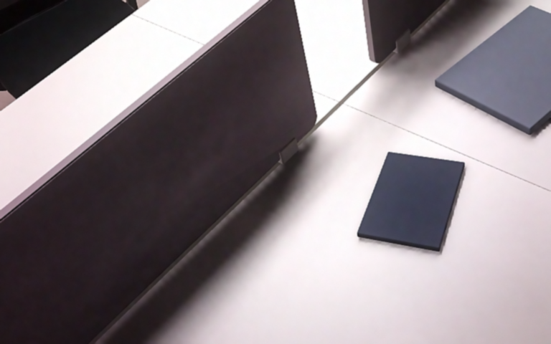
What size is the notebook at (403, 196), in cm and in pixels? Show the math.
Real span ≈ 15.2 cm
Opposite edges: (373, 188), (451, 211)
Span in pixels = sqrt((451 - 373)^2 + (211 - 188)^2) = 81 px
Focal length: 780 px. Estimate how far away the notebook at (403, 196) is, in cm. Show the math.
Distance from the camera = focal length * real span / span in pixels = 780 * 15.2 / 81 = 146.4 cm
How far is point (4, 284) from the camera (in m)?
1.16
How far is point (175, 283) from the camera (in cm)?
142.3
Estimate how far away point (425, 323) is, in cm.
127.2
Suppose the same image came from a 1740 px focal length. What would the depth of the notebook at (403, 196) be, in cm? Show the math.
Distance from the camera = focal length * real span / span in pixels = 1740 * 15.2 / 81 = 326.5 cm
